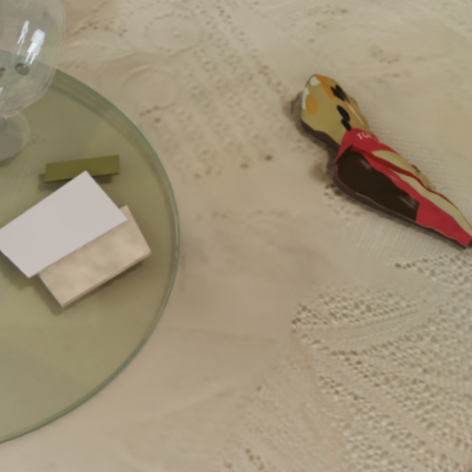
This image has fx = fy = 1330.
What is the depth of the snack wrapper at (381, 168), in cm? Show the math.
Real size: about 4.2 cm
Endpoints: (352, 197), (398, 153)
Apparent size = sqrt((398 - 352)^2 + (197 - 153)^2) = 64 px
Depth = focal length * real size / apparent size = 1330 * 4.2 / 64 = 87.3 cm
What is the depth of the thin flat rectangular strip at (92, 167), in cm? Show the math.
Real size: about 4.8 cm
Endpoints: (45, 173), (119, 164)
Apparent size = sqrt((119 - 45)^2 + (173 - 164)^2) = 75 px
Depth = focal length * real size / apparent size = 1330 * 4.8 / 75 = 85.1 cm
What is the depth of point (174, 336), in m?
0.793
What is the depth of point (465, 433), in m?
0.760
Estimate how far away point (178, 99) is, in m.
0.922
